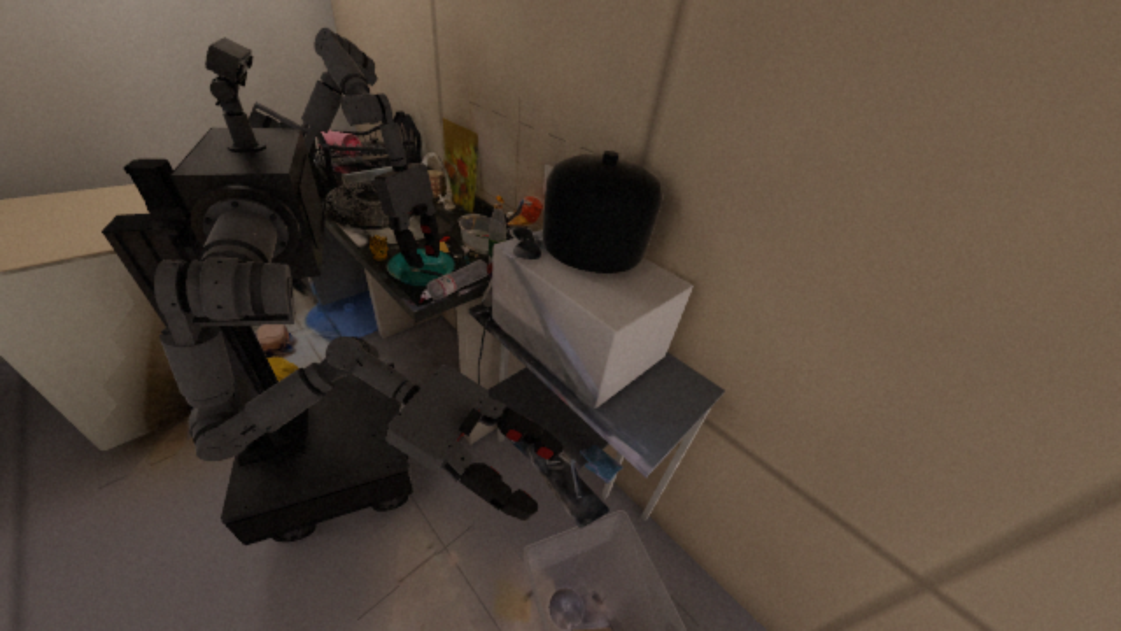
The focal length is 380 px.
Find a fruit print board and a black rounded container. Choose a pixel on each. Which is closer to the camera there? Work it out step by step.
Fruit print board: pixel (465, 169), depth ≈ 169.7 cm
Black rounded container: pixel (599, 237), depth ≈ 95.6 cm
Comparison: 95.6 < 169.7
Answer: black rounded container
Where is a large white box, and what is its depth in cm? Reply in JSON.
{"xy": [570, 312], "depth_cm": 95.4}
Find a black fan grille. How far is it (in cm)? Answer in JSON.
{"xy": [377, 216], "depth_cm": 154.4}
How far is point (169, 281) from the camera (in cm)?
54.8
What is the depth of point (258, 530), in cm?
121.4
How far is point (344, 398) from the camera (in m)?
1.50
